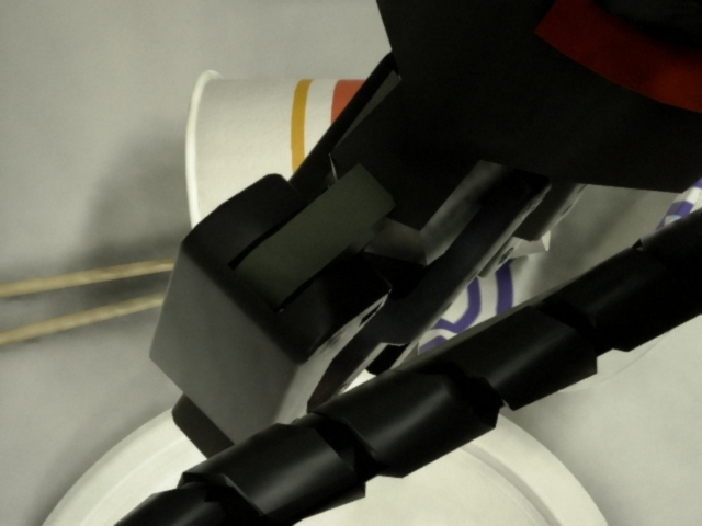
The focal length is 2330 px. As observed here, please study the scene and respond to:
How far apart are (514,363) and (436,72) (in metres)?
0.094

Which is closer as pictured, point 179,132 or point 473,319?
point 473,319

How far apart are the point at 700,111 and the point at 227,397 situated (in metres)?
0.098

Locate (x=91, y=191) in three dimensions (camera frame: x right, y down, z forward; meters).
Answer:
(-0.098, -0.027, 0.879)

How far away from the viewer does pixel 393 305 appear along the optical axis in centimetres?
40.2

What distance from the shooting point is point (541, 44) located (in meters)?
0.342

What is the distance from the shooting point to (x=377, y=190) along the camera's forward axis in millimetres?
367

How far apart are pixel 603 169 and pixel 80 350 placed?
0.519m

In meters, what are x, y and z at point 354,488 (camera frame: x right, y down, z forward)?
(0.000, 0.026, 0.267)

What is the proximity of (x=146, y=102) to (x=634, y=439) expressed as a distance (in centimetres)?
23.1

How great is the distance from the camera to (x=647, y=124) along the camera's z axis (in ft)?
1.147

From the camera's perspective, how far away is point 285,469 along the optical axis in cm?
26.3

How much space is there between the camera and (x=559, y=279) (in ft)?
2.706

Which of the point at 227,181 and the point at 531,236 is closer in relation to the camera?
the point at 531,236

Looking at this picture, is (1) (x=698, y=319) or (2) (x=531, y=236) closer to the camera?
(2) (x=531, y=236)

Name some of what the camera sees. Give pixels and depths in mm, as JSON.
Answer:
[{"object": "wooden stirrer", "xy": [55, 279], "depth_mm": 858}]

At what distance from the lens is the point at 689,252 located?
28.1cm

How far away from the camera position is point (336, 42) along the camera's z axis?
88.1 cm
